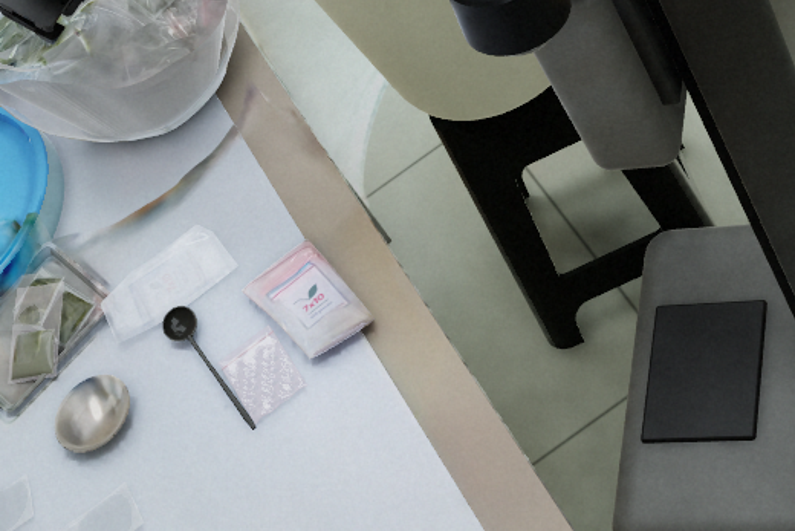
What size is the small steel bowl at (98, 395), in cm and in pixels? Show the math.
True size ≈ 9.1 cm
Opposite edges: (61, 444), (123, 381)
Apparent size = √((123 − 61)² + (444 − 381)²) = 88 px
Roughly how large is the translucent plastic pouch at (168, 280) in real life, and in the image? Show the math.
True size ≈ 14.9 cm
Opposite edges: (108, 325), (221, 243)
Apparent size = √((221 − 108)² + (325 − 243)²) = 140 px
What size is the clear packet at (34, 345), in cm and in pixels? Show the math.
True size ≈ 10.4 cm
Opposite edges: (31, 379), (40, 286)
Apparent size = √((40 − 31)² + (379 − 286)²) = 93 px
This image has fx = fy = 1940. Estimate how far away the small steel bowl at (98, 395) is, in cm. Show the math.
Depth = focal length × true size / apparent size = 1940 × 9.1 / 88 = 200.6 cm
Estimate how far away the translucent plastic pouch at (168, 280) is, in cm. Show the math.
Depth = focal length × true size / apparent size = 1940 × 14.9 / 140 = 206.5 cm
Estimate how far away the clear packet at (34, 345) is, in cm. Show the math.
Depth = focal length × true size / apparent size = 1940 × 10.4 / 93 = 216.9 cm
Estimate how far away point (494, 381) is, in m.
2.85
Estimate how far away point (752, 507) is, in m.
2.37
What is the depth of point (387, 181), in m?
3.13
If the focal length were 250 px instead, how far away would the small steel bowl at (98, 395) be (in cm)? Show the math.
Depth = focal length × true size / apparent size = 250 × 9.1 / 88 = 25.9 cm
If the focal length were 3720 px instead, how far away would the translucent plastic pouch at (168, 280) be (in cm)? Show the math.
Depth = focal length × true size / apparent size = 3720 × 14.9 / 140 = 395.9 cm
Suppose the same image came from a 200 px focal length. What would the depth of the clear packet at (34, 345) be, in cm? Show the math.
Depth = focal length × true size / apparent size = 200 × 10.4 / 93 = 22.4 cm
